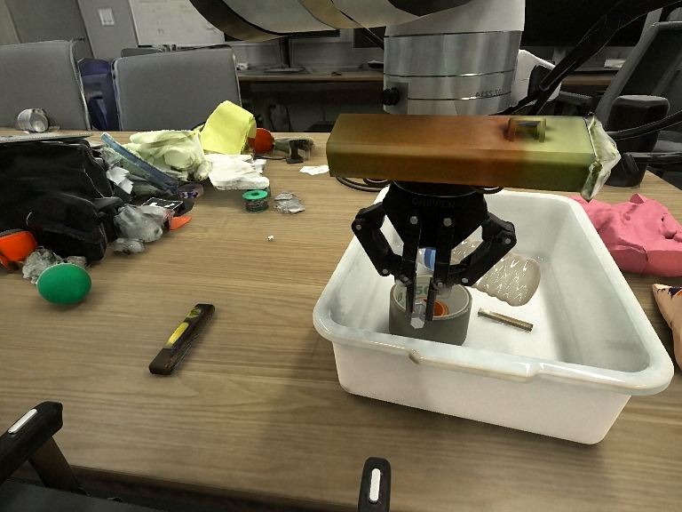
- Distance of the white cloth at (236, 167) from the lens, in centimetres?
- 84.4 cm
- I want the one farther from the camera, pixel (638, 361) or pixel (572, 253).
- Pixel (572, 253)
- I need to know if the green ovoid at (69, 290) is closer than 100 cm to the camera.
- Yes
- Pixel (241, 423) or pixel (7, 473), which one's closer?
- Pixel (7, 473)
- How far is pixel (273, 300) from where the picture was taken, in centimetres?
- 51.6 cm
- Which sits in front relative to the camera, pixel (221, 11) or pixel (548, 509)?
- Pixel (221, 11)
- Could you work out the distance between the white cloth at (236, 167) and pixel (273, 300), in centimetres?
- 43.2 cm
